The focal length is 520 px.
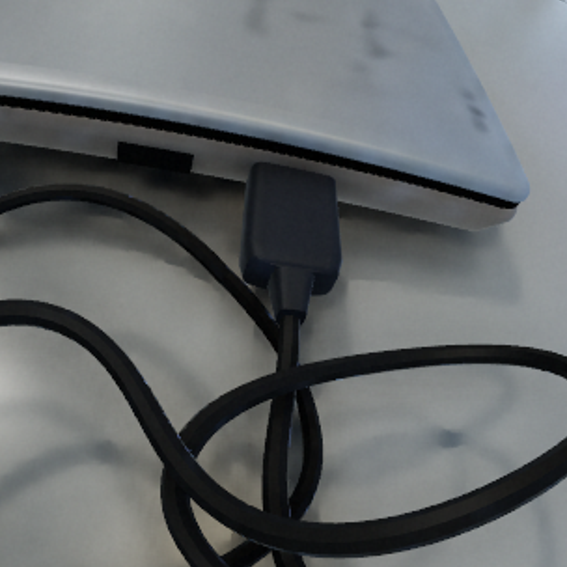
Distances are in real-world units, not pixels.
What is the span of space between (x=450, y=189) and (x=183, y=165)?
47mm

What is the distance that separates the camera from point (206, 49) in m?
0.09

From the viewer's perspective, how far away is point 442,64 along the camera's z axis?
115 mm

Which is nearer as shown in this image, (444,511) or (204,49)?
(444,511)

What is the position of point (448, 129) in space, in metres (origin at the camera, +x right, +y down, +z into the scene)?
(0.031, -0.030, 0.095)

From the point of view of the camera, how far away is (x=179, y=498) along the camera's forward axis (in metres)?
0.05

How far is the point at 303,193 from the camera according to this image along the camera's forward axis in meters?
0.08

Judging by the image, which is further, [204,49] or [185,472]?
[204,49]

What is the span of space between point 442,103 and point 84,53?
0.232 feet

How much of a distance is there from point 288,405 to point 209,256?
32 mm

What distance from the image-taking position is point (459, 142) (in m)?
0.09

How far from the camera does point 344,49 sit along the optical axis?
104mm

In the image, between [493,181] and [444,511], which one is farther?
[493,181]

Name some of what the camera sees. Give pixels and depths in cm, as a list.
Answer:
- black plug (282,252): 7.4 cm
- black cord (553,469): 3.6 cm

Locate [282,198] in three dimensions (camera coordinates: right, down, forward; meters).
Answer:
(0.000, -0.013, 0.080)

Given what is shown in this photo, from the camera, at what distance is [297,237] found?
0.249ft

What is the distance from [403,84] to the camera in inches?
3.99

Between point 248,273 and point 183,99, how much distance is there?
3.0 cm
